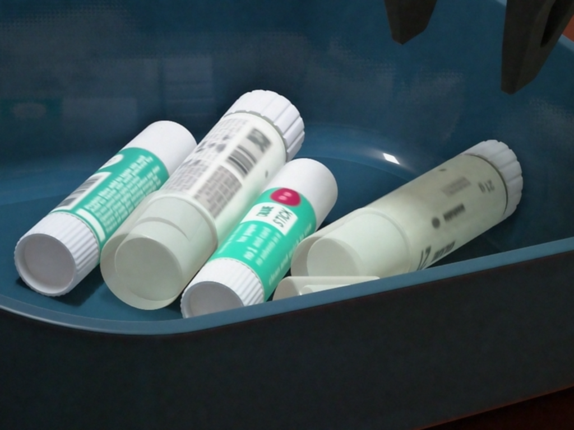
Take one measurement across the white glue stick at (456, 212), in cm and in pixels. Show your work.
True size ≈ 2.3 cm
Edges: (432, 169), (471, 239)
Apparent size = sqrt((471 - 432)^2 + (239 - 169)^2) = 80 px
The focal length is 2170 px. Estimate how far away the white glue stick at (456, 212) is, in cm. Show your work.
Depth = focal length * true size / apparent size = 2170 * 2.3 / 80 = 62.4 cm
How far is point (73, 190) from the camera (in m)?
0.623
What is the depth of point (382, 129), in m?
0.679
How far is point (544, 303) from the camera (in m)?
0.544
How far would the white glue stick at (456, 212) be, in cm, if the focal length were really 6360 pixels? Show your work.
Depth = focal length * true size / apparent size = 6360 * 2.3 / 80 = 182.8 cm
